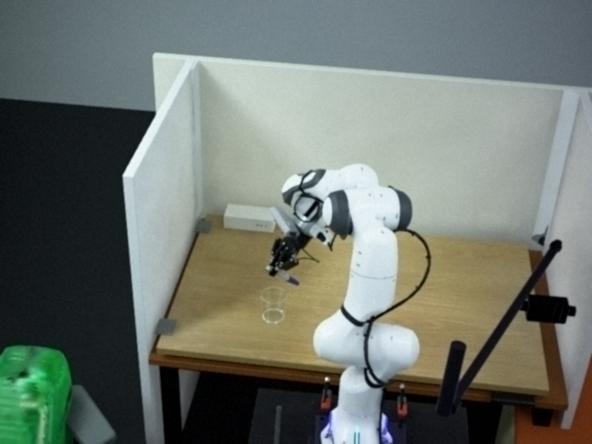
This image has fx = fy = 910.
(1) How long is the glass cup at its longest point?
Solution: About 0.12 m
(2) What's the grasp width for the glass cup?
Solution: About 0.08 m
